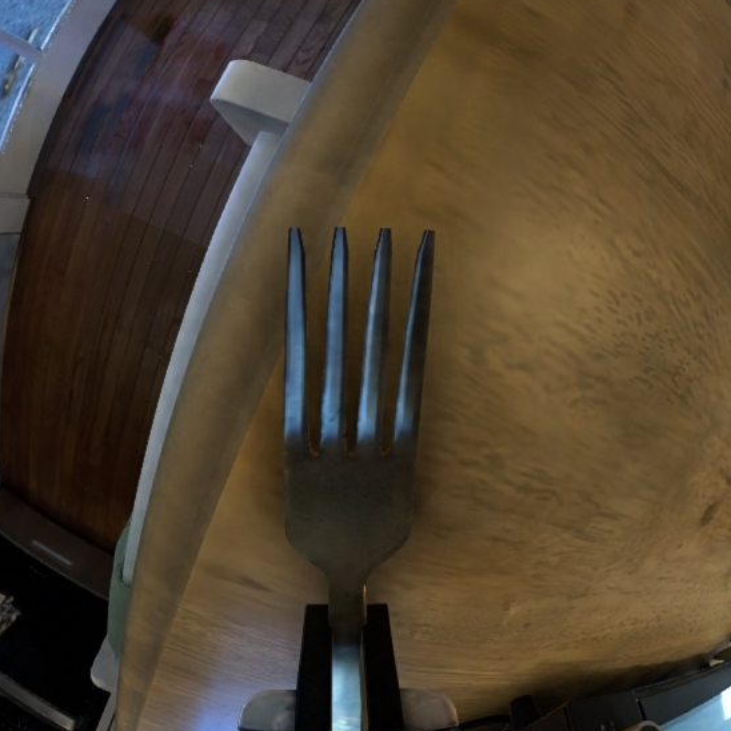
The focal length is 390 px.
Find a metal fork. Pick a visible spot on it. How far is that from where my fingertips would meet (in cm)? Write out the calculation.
Where the fingertips would meet: pixel (345, 623), depth ≈ 8.8 cm
Metal fork: pixel (346, 510), depth ≈ 7.6 cm
Forward = object depth − fingertip depth = 7.6 − 8.8 = -1.2 cm
Right of the fingertips ≈ 0.0 cm
Down from the fingertips ≈ -4.1 cm
Total distance = √(forward² + right² + down²) = √((-1.2)² + 0.0² + (-4.1)²) = 4.3 cm
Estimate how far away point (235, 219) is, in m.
0.16
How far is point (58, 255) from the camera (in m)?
0.94
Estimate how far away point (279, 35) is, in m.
0.79
